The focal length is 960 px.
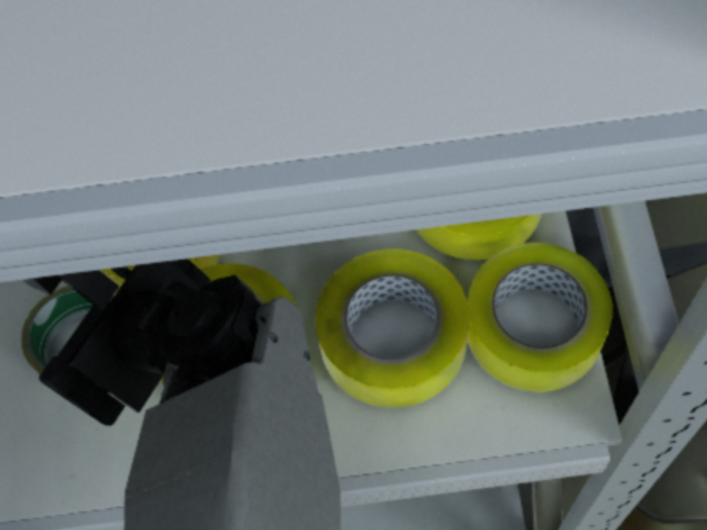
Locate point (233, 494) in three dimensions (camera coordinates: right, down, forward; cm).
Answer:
(-6.1, 11.7, 48.9)

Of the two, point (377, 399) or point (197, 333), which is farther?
point (377, 399)

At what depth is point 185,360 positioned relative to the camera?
0.574 metres

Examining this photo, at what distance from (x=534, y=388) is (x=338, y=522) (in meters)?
0.326

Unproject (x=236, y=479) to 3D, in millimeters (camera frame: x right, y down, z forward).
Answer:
(-60, 110, 493)

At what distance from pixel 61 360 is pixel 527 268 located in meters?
0.396

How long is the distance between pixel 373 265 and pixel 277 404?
12.60 inches

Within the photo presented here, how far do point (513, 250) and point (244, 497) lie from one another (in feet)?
1.391

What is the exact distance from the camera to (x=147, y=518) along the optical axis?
0.519 metres

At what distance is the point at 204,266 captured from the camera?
0.885 meters

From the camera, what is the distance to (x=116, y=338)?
67.3cm

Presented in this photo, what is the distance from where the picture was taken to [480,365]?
33.09 inches

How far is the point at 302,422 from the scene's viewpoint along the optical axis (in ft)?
1.811

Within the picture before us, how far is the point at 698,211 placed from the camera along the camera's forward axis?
1263mm

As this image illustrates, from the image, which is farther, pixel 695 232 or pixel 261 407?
pixel 695 232

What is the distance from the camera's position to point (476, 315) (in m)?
0.815

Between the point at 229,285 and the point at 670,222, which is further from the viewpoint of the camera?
the point at 670,222
